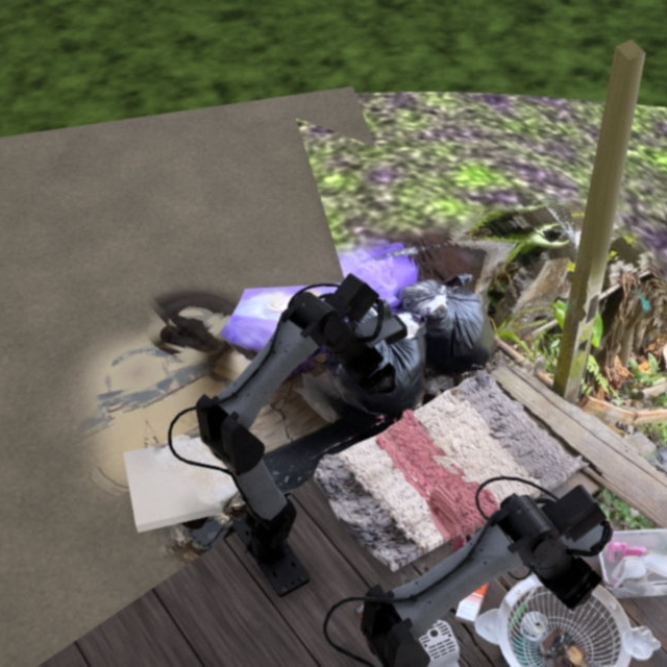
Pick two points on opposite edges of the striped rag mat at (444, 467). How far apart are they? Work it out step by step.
Actual size ~ 47.7 cm
Edges: (340, 525), (533, 419)
Apparent size = sqrt((533 - 340)**2 + (525 - 419)**2) = 220 px
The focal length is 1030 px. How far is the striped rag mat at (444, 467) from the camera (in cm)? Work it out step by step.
Distance = focal length * actual size / apparent size = 1030 * 47.7 / 220 = 223.3 cm
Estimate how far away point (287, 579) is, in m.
1.94
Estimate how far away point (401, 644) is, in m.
1.36
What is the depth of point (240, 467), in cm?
168.6
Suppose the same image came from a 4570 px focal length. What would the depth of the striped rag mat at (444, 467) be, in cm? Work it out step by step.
Distance = focal length * actual size / apparent size = 4570 * 47.7 / 220 = 990.9 cm
